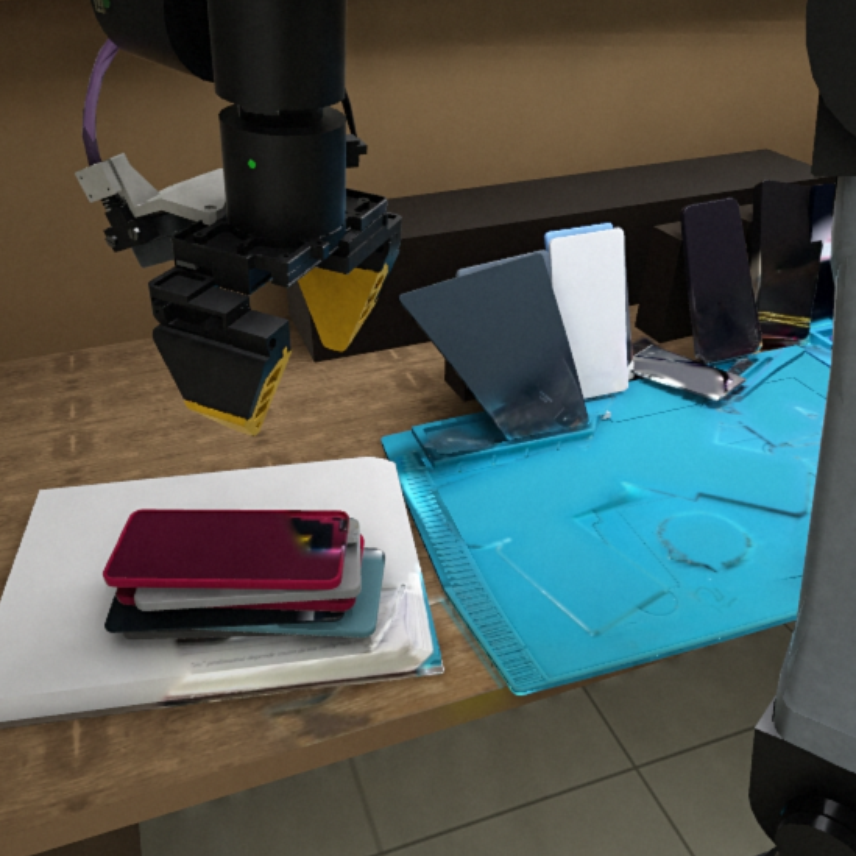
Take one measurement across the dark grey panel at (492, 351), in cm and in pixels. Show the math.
Physical span ≈ 14.7 cm
Endpoints: (469, 273), (519, 437)
Span in the image = √((519 - 469)² + (437 - 273)²) = 171 px
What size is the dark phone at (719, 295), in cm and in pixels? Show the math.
Physical span ≈ 15.5 cm
Endpoints: (704, 202), (730, 360)
Span in the image = √((730 - 704)² + (360 - 202)²) = 160 px
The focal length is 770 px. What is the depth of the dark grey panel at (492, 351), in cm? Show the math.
Depth = focal length · physical span / span in the image = 770 · 14.7 / 171 = 66.2 cm
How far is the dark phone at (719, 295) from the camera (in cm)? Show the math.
Depth = focal length · physical span / span in the image = 770 · 15.5 / 160 = 74.6 cm
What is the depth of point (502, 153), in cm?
86.6
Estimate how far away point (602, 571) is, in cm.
55.2
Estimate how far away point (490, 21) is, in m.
0.780
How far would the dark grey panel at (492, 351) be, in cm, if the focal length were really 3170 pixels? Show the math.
Depth = focal length · physical span / span in the image = 3170 · 14.7 / 171 = 272.5 cm
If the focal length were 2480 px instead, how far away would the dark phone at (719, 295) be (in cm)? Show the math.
Depth = focal length · physical span / span in the image = 2480 · 15.5 / 160 = 240.2 cm
